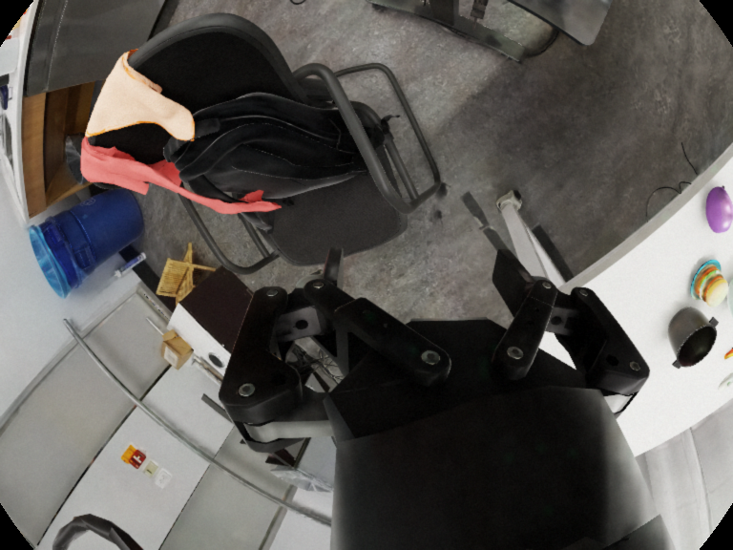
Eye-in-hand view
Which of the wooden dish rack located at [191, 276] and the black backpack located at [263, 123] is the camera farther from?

the wooden dish rack

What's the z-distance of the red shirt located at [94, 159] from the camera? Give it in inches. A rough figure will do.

15 in

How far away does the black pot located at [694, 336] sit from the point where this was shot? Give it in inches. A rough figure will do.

14 in

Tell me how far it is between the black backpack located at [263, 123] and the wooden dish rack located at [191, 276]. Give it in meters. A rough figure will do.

1.58 m

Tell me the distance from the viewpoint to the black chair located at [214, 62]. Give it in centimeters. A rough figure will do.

33 cm

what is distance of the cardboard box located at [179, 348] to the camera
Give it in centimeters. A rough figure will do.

153 cm

